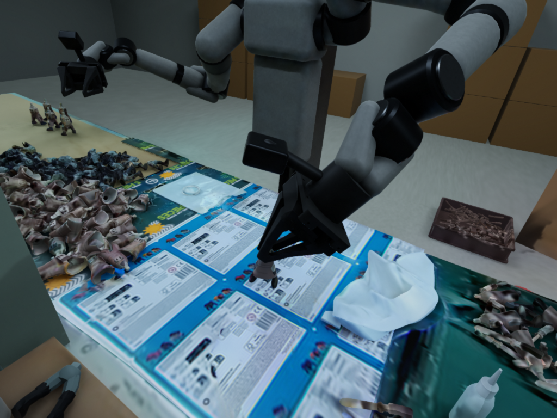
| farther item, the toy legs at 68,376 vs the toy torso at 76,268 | toy torso |
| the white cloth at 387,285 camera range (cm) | 42.0 |
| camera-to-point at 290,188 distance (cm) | 35.8 |
